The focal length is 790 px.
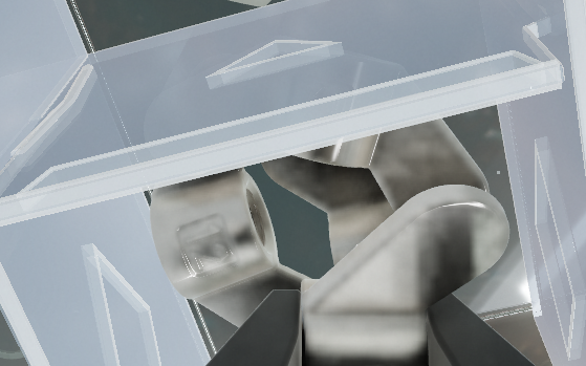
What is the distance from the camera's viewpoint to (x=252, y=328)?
9.8 centimetres

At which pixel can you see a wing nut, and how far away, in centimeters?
(372, 283), 9.8 centimeters

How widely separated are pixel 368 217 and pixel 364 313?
0.03m

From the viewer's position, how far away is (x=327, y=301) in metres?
0.10

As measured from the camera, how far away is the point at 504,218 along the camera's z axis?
92 millimetres

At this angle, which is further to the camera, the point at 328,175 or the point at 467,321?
the point at 328,175

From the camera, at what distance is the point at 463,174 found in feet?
0.38

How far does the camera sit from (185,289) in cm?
12.9

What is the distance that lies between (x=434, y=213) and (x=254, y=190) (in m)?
0.05

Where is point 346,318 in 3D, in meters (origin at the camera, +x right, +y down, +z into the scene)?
(0.007, 0.017, 0.101)

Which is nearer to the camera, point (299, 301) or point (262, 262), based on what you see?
point (299, 301)

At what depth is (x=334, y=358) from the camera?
99mm

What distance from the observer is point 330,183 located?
5.21 inches

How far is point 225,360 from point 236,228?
3.7 centimetres

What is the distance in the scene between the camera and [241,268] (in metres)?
0.13

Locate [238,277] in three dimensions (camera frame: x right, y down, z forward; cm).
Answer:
(-0.9, 1.6, 13.0)
